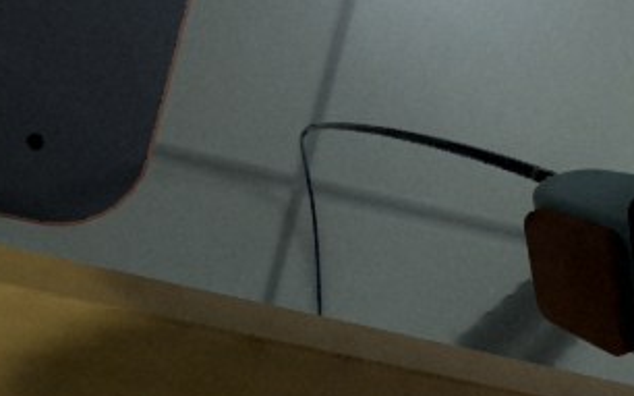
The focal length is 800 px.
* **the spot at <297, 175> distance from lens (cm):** 92
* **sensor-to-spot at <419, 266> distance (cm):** 99
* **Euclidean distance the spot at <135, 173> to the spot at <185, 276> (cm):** 34
